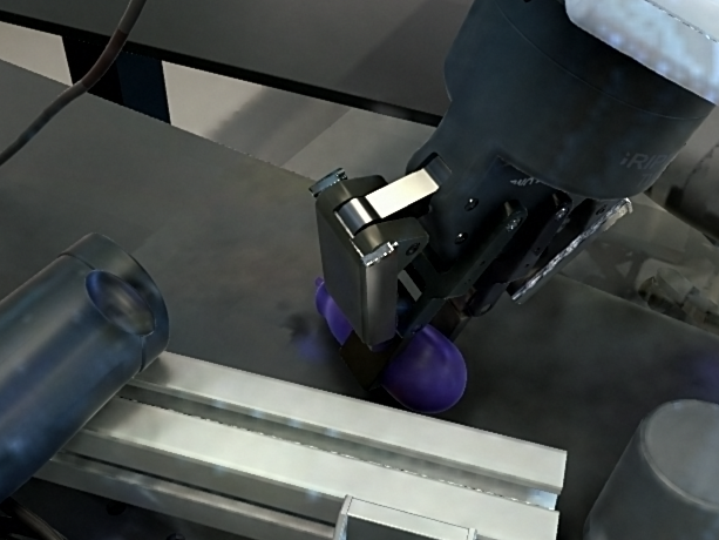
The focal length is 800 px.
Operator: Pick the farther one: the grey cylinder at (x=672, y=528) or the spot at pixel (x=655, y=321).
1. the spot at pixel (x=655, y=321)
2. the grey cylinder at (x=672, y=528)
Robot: 1
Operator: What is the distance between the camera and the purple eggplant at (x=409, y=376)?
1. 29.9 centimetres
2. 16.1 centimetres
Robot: 1
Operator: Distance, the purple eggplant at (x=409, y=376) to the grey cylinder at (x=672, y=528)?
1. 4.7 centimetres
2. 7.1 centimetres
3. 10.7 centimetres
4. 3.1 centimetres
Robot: 3
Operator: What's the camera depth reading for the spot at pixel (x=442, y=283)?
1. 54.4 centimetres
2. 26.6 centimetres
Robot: 2
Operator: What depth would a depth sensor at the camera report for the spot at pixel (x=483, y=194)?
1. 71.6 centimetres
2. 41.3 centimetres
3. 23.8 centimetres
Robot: 3
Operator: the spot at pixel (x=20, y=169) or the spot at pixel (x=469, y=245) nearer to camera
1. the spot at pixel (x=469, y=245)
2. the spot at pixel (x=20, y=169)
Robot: 1
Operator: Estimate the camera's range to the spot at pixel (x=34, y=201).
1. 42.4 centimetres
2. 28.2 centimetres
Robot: 1
